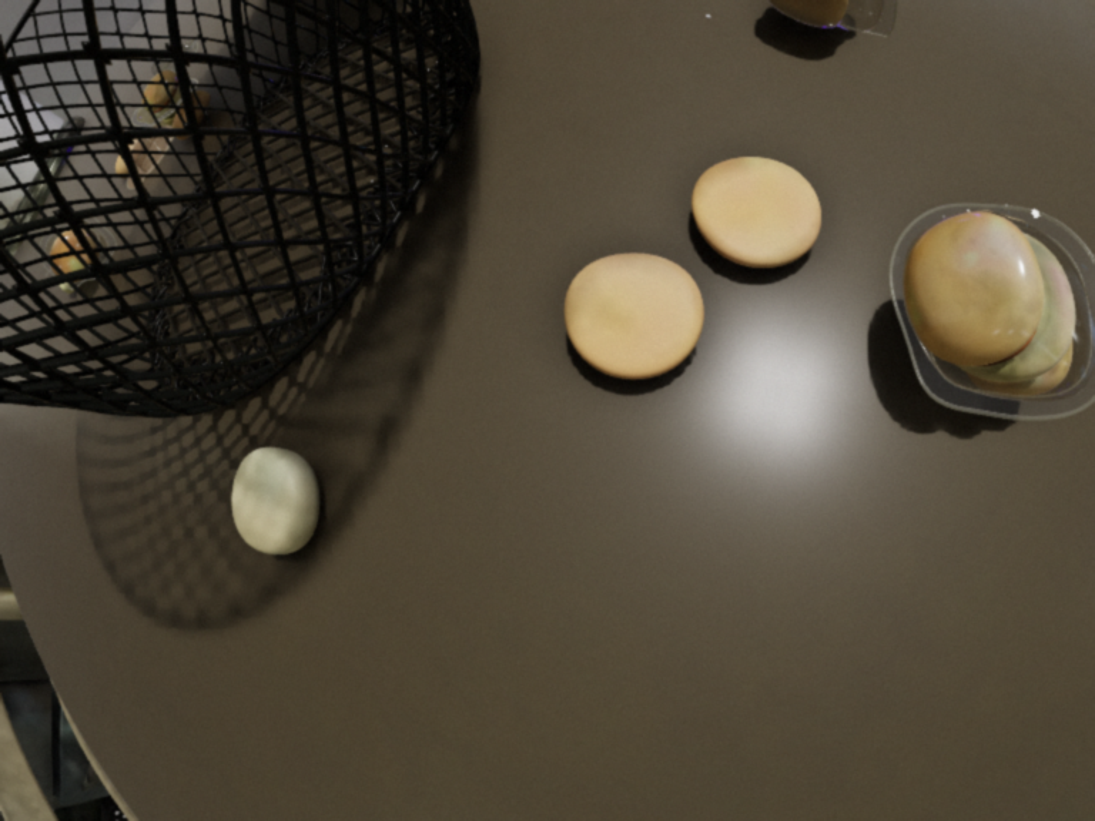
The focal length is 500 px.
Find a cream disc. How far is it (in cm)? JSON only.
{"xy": [633, 337], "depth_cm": 8.0}
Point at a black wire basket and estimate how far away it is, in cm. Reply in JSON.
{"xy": [60, 381], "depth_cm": 5.5}
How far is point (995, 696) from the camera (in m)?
0.053
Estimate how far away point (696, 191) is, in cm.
8.4
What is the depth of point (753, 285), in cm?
8.3
